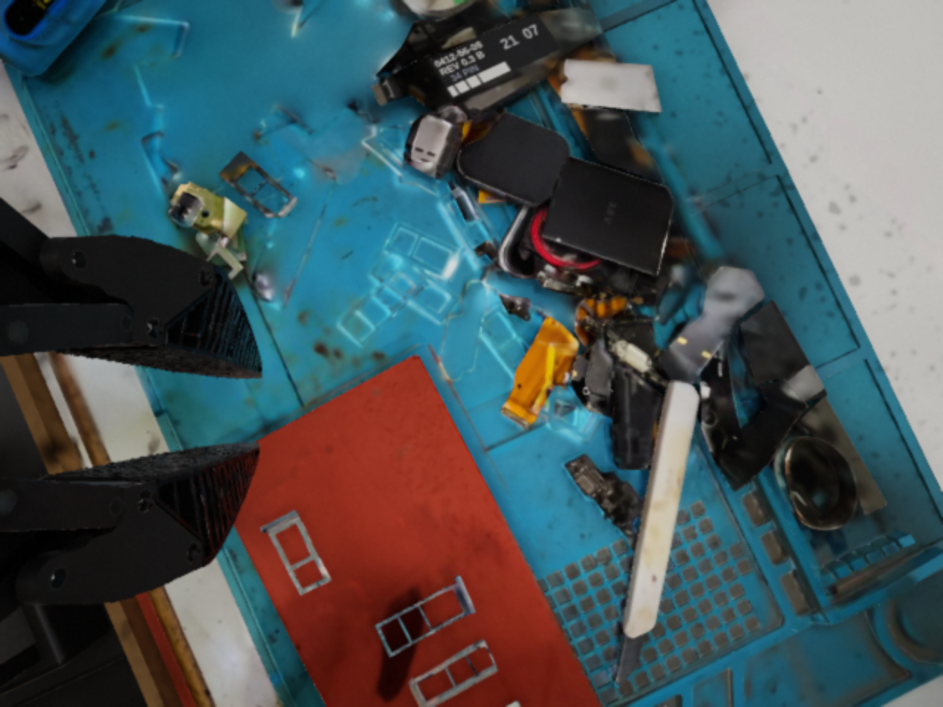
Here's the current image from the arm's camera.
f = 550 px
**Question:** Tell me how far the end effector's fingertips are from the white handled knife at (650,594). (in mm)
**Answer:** About 180 millimetres from the white handled knife at (650,594).

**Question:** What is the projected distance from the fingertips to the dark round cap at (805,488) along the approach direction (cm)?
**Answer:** The dark round cap at (805,488) is 6.7 centimetres ahead.

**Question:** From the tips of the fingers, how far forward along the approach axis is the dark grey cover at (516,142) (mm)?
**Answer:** Around 44 millimetres forward.

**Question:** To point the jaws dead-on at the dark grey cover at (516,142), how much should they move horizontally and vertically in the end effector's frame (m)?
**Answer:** In the end effector's frame, pointing the fingers straight at the dark grey cover at (516,142) calls for a shift of 0.095 metres right and 0.116 metres up.

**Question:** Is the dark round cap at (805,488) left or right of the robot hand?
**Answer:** I'd say right.

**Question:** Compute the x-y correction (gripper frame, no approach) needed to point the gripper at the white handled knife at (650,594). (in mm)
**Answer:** The alignment correction needed for the white handled knife at (650,594) in the tool frame is 150 millimetres right and 78 millimetres down.

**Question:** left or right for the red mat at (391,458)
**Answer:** Pretty sure it's right.

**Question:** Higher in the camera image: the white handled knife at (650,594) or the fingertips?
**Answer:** The fingertips are higher in the camera image.

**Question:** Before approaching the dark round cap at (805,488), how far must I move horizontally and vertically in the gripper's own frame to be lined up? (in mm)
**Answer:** In gripper coordinates, pointing the fingers straight at the dark round cap at (805,488) calls for a shift of 219 millimetres right and 34 millimetres down.

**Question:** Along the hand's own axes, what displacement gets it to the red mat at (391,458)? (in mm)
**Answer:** In the end effector's own frame, reaching the red mat at (391,458) takes a move of 41 millimetres right, 21 millimetres down and 47 millimetres forward.

